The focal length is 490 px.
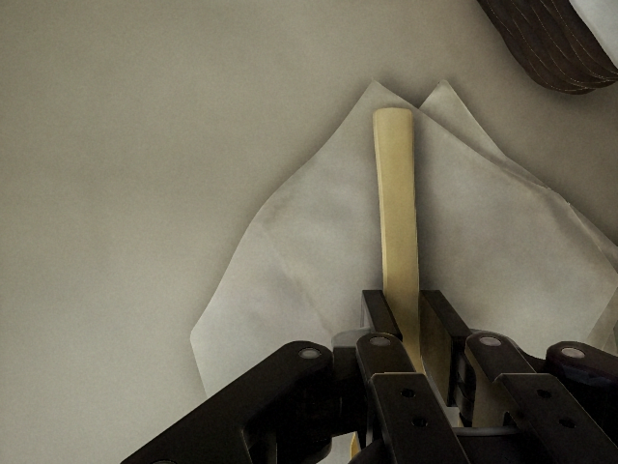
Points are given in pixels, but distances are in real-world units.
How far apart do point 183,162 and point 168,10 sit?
0.191 ft

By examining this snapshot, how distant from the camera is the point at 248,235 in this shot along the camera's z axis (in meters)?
0.175

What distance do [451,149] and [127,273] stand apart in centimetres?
12.6

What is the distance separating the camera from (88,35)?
182 mm

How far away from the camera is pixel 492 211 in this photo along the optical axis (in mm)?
178

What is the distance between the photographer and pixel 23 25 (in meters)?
0.181

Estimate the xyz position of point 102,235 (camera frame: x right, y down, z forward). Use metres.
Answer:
(-0.075, 0.001, 0.178)

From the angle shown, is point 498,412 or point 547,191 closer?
point 498,412

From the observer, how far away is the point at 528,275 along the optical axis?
0.177 meters

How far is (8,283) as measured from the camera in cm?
17.6

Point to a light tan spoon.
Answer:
(400, 150)

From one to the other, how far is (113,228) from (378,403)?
0.405 feet

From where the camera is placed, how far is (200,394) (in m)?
0.176

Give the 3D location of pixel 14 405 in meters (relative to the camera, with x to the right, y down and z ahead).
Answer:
(-0.105, 0.061, 0.173)

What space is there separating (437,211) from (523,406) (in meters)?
0.095

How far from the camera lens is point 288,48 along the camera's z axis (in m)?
0.184

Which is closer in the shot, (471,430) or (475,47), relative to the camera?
(471,430)
